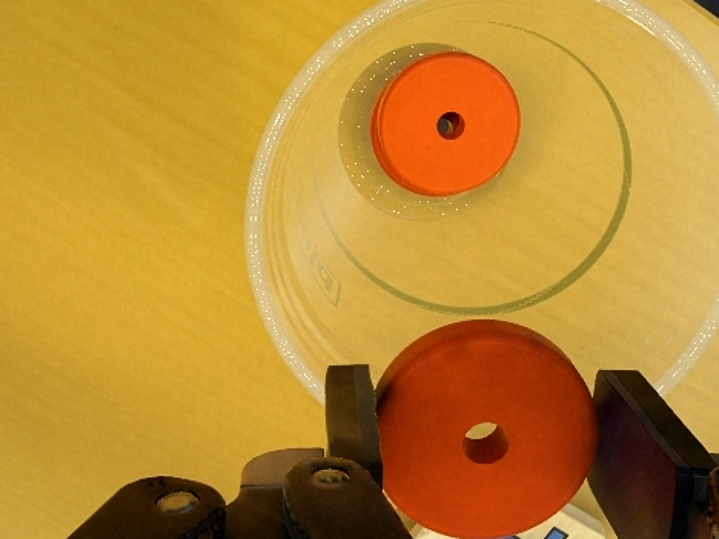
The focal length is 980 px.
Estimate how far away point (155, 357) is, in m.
0.303
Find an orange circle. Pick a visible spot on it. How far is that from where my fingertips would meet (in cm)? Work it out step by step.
Where the fingertips would meet: at (477, 415), depth: about 16.9 cm
Orange circle: at (434, 489), depth: about 16.3 cm
Forward = object depth - fingertip depth = 16.3 - 16.9 = -0.6 cm
Right of the fingertips: about -0.8 cm
Down from the fingertips: about 1.1 cm
Distance = sqrt(forward^2 + right^2 + down^2) = sqrt((-0.6)^2 + (-0.8)^2 + 1.1^2) = 1.5 cm
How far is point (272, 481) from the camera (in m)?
0.131
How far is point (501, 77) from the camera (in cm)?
25.8
